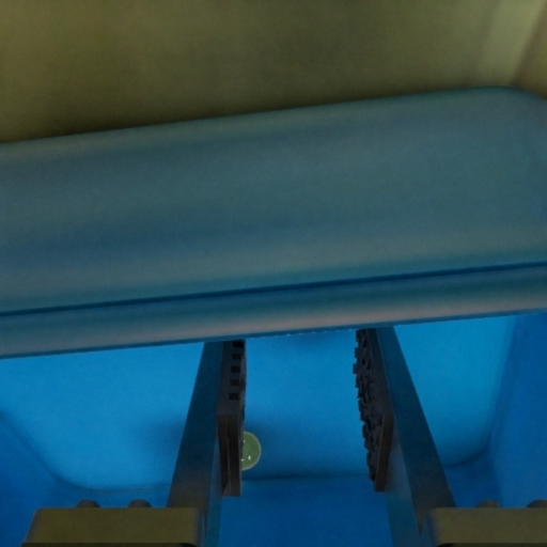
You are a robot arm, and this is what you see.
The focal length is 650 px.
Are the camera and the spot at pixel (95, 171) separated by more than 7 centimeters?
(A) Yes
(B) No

(A)

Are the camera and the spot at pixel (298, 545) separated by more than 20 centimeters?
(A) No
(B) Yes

(B)

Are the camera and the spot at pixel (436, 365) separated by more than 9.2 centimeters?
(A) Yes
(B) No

(A)

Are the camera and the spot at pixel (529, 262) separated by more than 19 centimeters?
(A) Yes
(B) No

(B)

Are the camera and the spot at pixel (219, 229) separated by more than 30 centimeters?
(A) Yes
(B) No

(B)

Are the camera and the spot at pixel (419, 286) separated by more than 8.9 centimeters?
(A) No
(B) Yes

(B)

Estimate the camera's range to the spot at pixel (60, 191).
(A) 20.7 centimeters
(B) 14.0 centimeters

(B)

